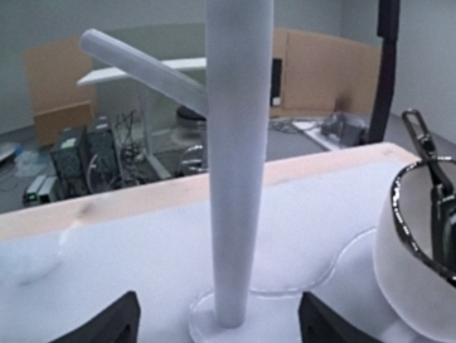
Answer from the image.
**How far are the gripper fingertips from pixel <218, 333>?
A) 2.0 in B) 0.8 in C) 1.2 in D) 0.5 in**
A

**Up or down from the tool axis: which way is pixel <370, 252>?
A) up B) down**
B

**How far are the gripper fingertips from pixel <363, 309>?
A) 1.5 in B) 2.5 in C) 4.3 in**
C

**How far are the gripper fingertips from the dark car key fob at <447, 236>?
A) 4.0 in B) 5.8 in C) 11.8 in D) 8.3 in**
B

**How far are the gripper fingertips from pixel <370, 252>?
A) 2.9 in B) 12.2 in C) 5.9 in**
C

